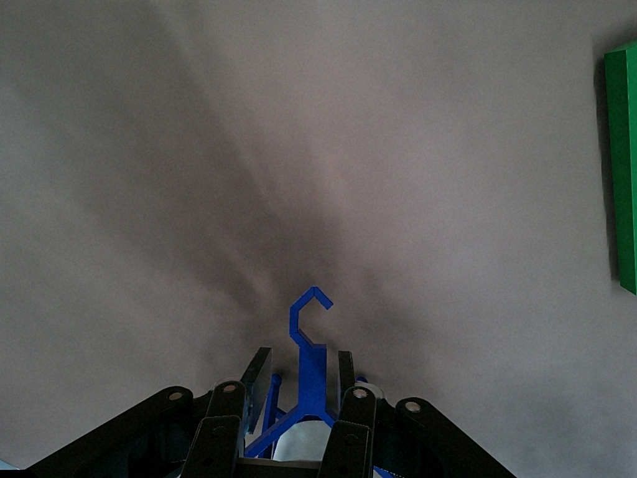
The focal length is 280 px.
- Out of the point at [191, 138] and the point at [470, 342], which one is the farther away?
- the point at [470, 342]
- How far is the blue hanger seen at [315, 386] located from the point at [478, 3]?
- 0.186 m
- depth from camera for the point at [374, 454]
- 0.098 m
